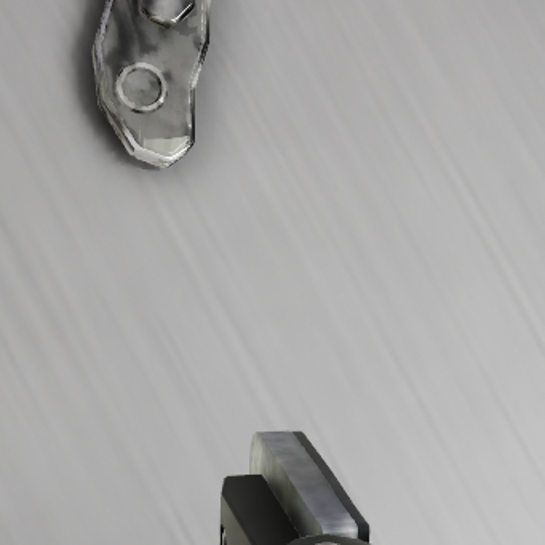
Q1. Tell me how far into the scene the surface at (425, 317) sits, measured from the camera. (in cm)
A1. 55.3cm

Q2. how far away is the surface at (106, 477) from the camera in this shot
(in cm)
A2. 52.7cm

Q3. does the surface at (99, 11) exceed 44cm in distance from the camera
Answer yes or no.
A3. Yes

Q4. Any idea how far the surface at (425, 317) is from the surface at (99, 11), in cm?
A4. 9.8cm

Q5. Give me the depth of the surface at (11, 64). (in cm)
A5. 54.5cm

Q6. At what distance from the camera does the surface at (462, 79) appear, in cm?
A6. 57.0cm

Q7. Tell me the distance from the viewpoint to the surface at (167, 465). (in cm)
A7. 53.1cm

